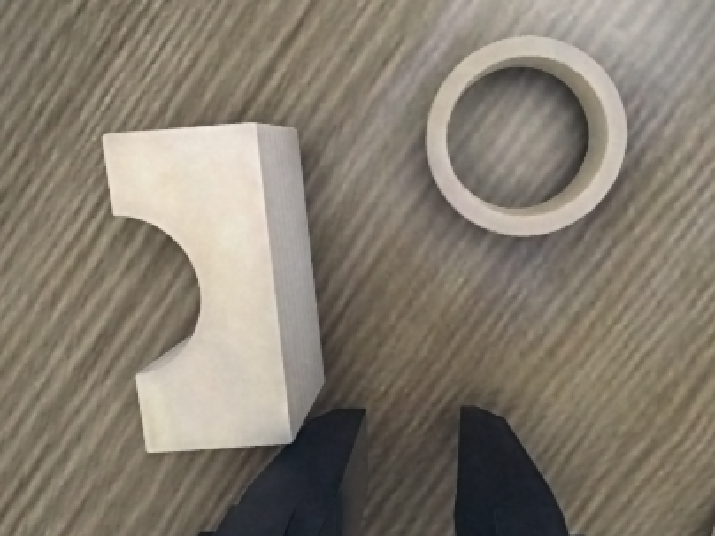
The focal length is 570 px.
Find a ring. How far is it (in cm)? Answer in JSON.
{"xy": [595, 184], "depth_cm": 12.0}
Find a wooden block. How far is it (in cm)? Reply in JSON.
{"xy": [262, 260], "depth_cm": 10.7}
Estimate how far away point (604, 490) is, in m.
0.142
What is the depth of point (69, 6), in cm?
13.2
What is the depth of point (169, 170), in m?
0.105
